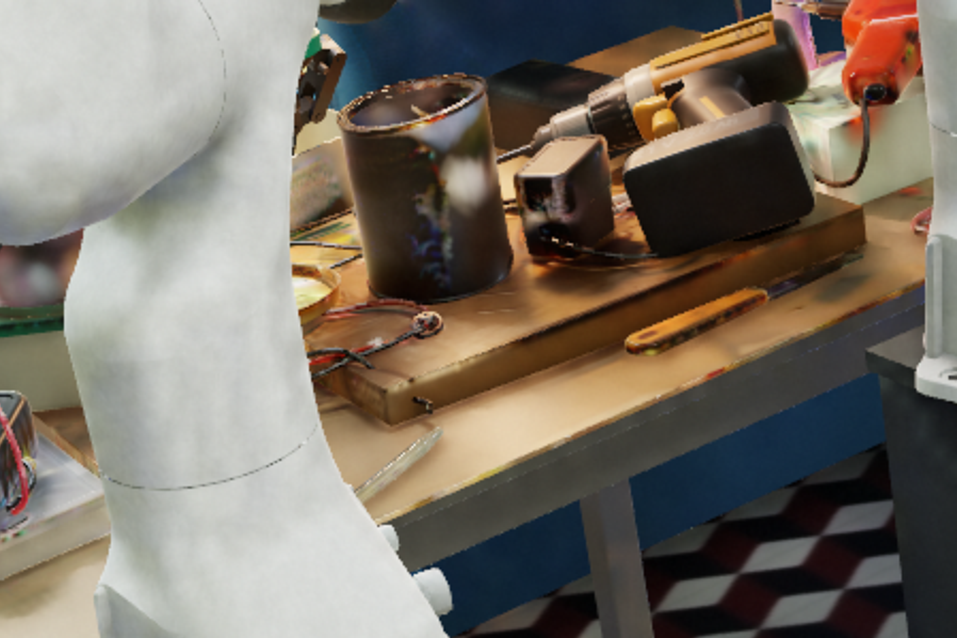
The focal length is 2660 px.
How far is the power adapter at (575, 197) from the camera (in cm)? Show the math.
Real size ≈ 6.3 cm
Endpoints: (518, 205), (611, 192)
Size in pixels = √((611 − 518)² + (205 − 192)²) = 94 px
Depth = focal length × real size ÷ size in pixels = 2660 × 6.3 ÷ 94 = 178.3 cm
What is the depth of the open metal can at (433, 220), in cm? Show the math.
Real size ≈ 15.2 cm
Endpoints: (407, 81), (449, 302)
Size in pixels = √((449 − 407)² + (302 − 81)²) = 225 px
Depth = focal length × real size ÷ size in pixels = 2660 × 15.2 ÷ 225 = 179.7 cm
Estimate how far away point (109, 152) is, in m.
1.123
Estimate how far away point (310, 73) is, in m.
1.916
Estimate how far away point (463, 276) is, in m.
1.692
